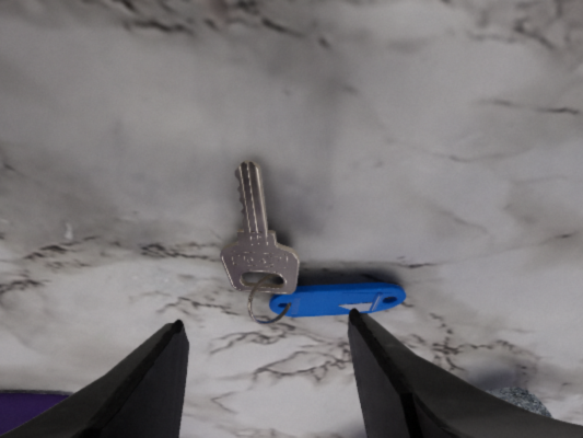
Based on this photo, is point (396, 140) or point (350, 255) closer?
point (396, 140)

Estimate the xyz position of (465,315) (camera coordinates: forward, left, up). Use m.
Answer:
(0.205, -0.070, -0.039)

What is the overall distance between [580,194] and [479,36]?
0.237 ft

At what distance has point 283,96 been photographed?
13.3cm

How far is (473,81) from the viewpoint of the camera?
13.6 cm

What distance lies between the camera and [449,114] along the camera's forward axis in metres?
0.142

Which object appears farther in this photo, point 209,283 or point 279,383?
point 279,383

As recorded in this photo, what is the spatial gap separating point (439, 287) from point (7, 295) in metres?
0.151

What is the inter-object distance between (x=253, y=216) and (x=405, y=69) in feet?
0.195

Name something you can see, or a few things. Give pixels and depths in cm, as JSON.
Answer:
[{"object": "blue key tag", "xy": [373, 296], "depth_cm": 18.0}, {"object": "silver key", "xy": [254, 233], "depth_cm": 15.8}]

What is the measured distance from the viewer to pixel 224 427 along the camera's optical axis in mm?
245

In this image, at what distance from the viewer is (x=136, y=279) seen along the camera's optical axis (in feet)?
0.565

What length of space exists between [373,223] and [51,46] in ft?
0.340

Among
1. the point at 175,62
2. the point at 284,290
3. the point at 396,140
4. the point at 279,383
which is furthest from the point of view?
the point at 279,383

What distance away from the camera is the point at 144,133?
13.6 cm

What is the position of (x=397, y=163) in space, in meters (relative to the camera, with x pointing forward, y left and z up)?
(0.151, -0.031, 0.016)

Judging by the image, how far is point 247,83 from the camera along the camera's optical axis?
0.425 feet

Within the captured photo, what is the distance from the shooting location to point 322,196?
0.514ft
